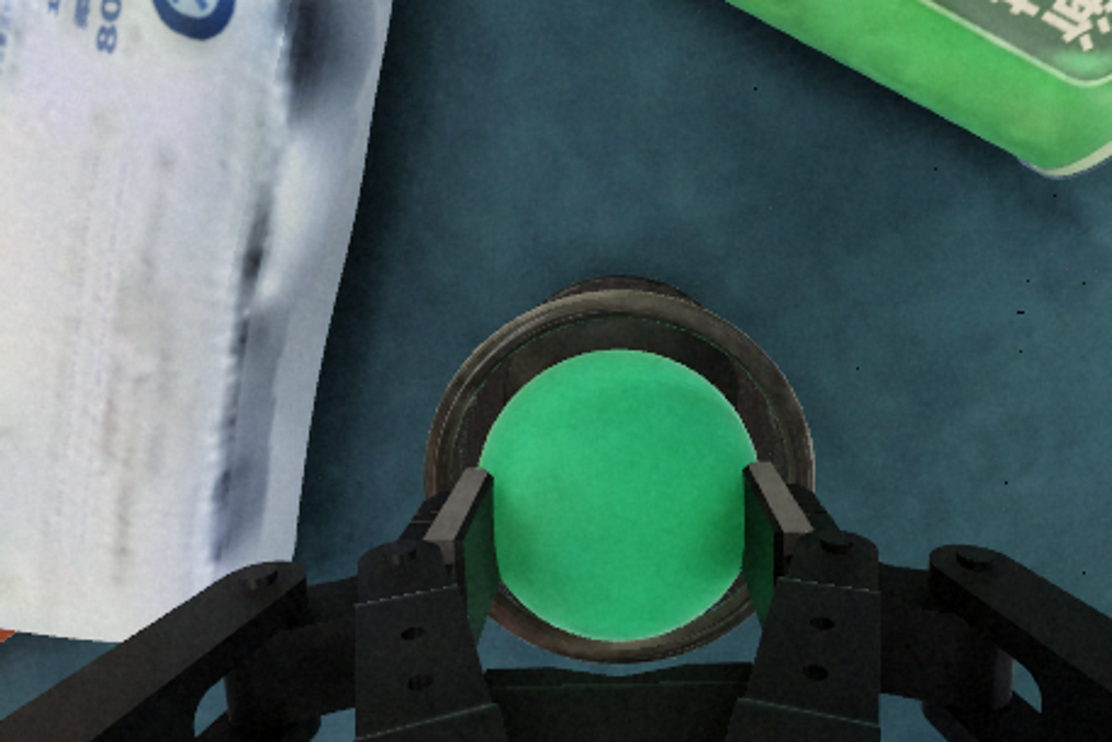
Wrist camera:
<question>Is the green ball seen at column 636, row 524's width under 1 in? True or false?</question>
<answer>false</answer>
